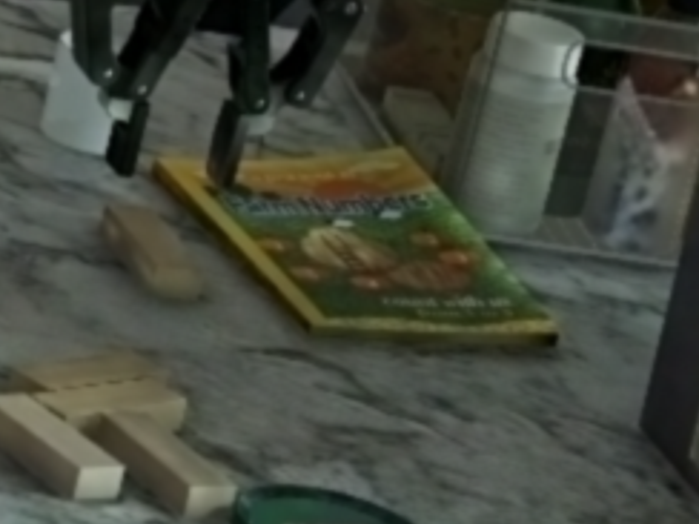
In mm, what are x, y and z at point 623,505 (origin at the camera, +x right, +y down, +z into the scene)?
(121, 108, 3287)

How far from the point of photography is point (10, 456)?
10.375ft

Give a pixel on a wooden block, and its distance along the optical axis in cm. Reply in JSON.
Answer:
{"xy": [147, 253], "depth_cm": 339.8}

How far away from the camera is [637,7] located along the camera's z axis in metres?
3.597

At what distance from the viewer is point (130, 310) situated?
3.367 metres

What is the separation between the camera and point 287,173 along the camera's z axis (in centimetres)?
356.0

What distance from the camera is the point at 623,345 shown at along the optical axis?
3485 millimetres

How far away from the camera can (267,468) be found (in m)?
3.224

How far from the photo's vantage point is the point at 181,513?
3143mm

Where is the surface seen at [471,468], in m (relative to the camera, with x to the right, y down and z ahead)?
(0.054, 0.091, 3.284)

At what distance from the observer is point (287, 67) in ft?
11.201
